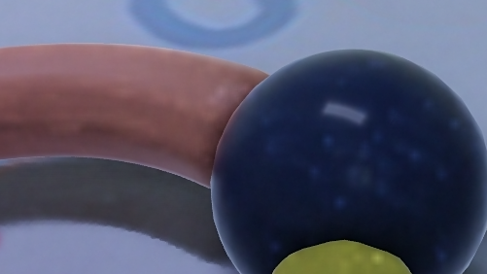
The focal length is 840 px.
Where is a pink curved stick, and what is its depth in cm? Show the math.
Pixel: (65, 116)
Edge pixels: (69, 156), (76, 42)
Size in the image = sqrt((76 - 69)**2 + (156 - 42)**2) = 114 px
Actual size ~ 1.8 cm
Distance = focal length * actual size / size in the image = 840 * 1.8 / 114 = 13.3 cm
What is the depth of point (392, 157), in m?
0.09
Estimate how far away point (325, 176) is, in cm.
9.2
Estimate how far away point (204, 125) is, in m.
0.12
